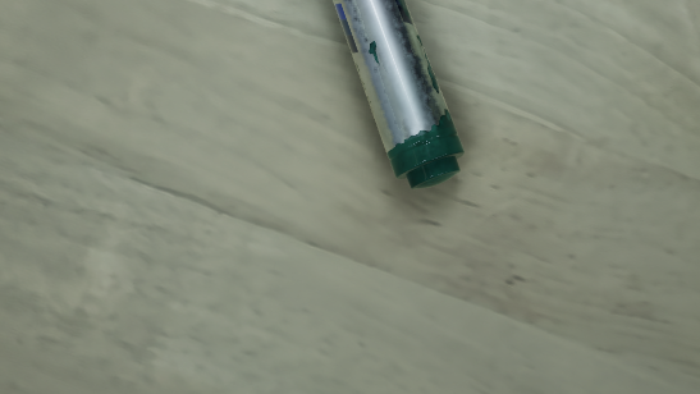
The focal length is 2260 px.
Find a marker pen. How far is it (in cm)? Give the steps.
Pixel: (380, 22)
Edges: (348, 43), (413, 19)
Apparent size = √((413 - 348)² + (43 - 19)²) = 69 px
Real size ≈ 1.9 cm
Depth = focal length · real size / apparent size = 2260 · 1.9 / 69 = 62.2 cm
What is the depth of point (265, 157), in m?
0.607
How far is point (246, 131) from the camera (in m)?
0.608
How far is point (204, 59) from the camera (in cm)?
61.3
